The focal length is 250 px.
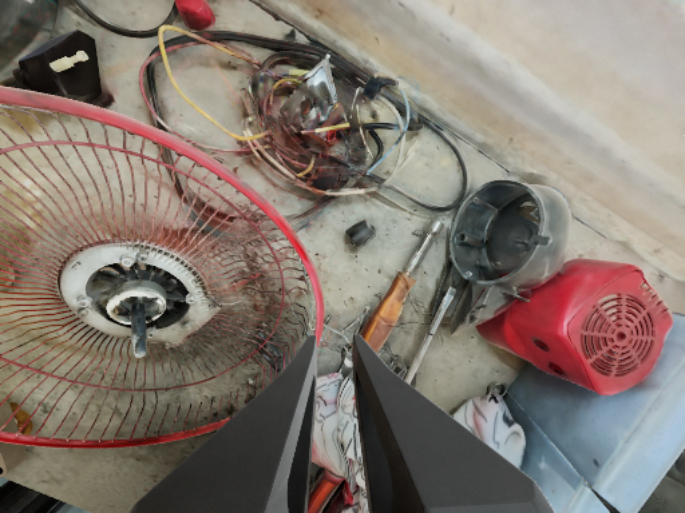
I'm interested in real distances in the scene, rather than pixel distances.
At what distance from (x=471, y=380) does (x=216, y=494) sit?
0.32 meters

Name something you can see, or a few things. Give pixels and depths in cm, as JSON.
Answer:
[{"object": "red wire fan guard", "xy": [177, 302], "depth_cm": 22.4}, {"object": "red plastic motor cover", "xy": [588, 286], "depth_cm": 19.4}, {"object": "orange handled nut driver", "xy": [391, 303], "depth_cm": 25.7}, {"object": "dark grey power cord", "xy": [169, 22], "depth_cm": 23.7}]

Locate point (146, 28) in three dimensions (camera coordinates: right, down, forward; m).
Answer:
(-0.186, -0.217, 0.242)

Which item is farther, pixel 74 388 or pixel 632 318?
pixel 74 388

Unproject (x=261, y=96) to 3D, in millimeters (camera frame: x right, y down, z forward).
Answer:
(-77, -153, 244)

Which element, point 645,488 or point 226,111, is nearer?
point 645,488

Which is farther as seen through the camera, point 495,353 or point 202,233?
point 495,353

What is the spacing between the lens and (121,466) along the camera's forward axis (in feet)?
0.85

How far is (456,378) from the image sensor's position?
28.6cm

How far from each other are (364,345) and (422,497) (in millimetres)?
59

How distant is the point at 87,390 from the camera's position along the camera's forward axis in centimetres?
25.2

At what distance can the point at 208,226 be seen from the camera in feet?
0.82

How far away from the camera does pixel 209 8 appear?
9.23 inches

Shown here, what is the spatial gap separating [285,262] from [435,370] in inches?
8.00

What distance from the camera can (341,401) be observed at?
244 millimetres

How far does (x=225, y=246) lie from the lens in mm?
257

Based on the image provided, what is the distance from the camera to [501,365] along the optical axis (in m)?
0.29

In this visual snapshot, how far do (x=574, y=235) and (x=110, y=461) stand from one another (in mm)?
551
